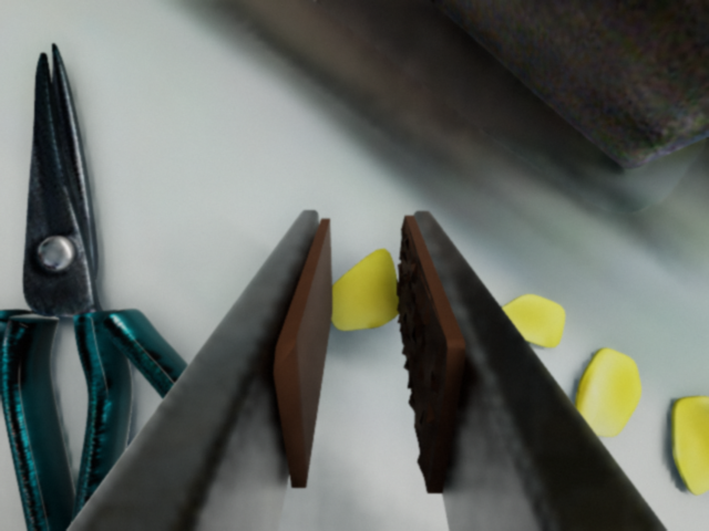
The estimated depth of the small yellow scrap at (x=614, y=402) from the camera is 4.1 in.
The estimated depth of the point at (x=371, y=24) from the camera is 4.5 in.
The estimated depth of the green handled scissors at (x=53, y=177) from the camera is 4.2 in.
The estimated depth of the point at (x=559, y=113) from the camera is 4.3 in.
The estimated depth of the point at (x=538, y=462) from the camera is 1.0 in.
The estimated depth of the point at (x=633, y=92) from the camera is 3.3 in.
